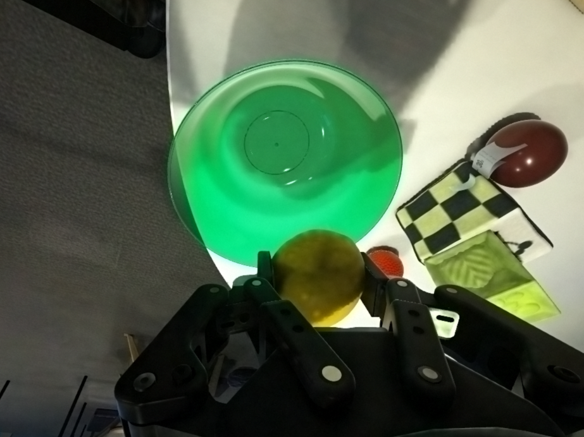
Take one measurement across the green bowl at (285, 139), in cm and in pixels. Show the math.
Actual size ≈ 14.9 cm
Opposite edges: (169, 187), (399, 131)
Apparent size = √((399 − 169)² + (187 − 131)²) = 237 px
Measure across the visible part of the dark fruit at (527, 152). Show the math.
Actual size ≈ 5.2 cm
Opposite edges: (523, 120), (532, 185)
Apparent size = √((532 − 523)² + (185 − 120)²) = 66 px
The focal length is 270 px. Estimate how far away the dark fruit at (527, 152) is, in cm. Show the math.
Depth = focal length × actual size / apparent size = 270 × 5.2 / 66 = 21.3 cm
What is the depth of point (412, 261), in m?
0.349
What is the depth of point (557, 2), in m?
0.183
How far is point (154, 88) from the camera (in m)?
0.879
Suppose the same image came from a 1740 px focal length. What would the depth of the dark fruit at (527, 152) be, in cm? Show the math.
Depth = focal length × actual size / apparent size = 1740 × 5.2 / 66 = 137.1 cm
